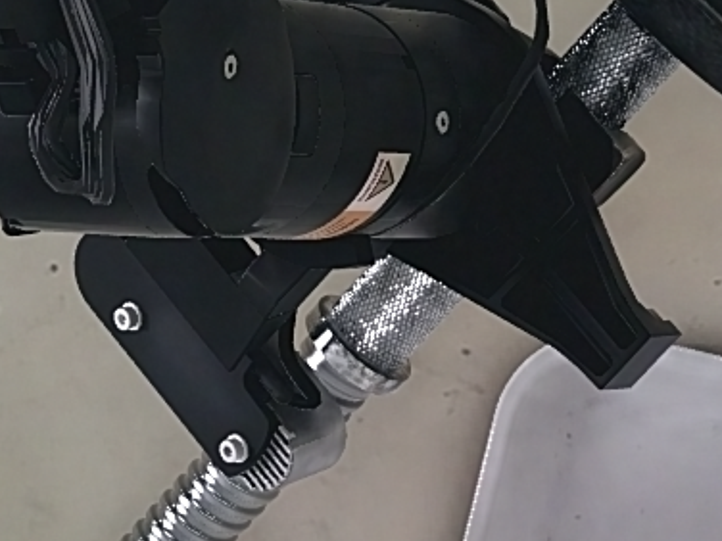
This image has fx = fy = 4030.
How much is the distance from the surface at [636, 480] to the surface at [584, 288]?
A. 194 mm B. 381 mm
-> A.
If I drew a straight line from the surface at [148, 350] to the surface at [388, 261], how long would it be?
A. 102 mm B. 218 mm
-> A.
Camera distance of the surface at [112, 534]?
A. 1208 mm B. 265 mm C. 566 mm
-> A.
Let me check the distance from the surface at [112, 534] to the surface at [621, 31].
A. 53 mm B. 115 mm C. 25 mm D. 246 mm
-> D.
Can you tell how far the surface at [388, 261] is from the camera?
A. 686 mm B. 265 mm C. 1104 mm D. 426 mm
-> C.
Say which is more distant from the camera: the surface at [636, 480] or the surface at [584, 288].
A. the surface at [584, 288] B. the surface at [636, 480]
-> B.
What is the depth value of the surface at [148, 350]?
A. 511 mm B. 1026 mm C. 2060 mm
-> B.
the depth at the surface at [154, 517]?
A. 595 mm B. 310 mm C. 162 mm D. 1142 mm
-> D.
